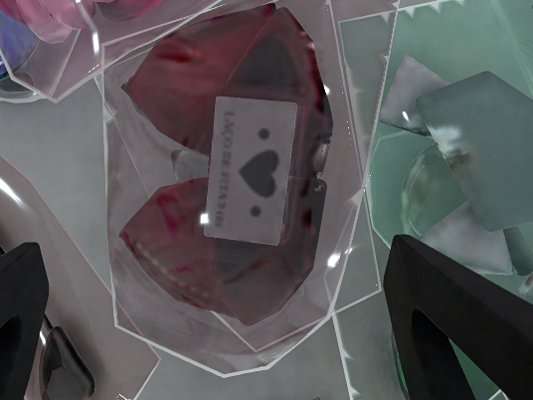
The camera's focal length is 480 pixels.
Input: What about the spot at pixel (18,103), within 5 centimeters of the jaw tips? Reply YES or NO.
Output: NO
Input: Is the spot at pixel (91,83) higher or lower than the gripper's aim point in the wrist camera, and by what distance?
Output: up 0.5 centimeters
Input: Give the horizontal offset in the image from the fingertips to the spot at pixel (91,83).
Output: left 4.5 centimeters
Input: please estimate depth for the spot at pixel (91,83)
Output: 17.5 centimeters
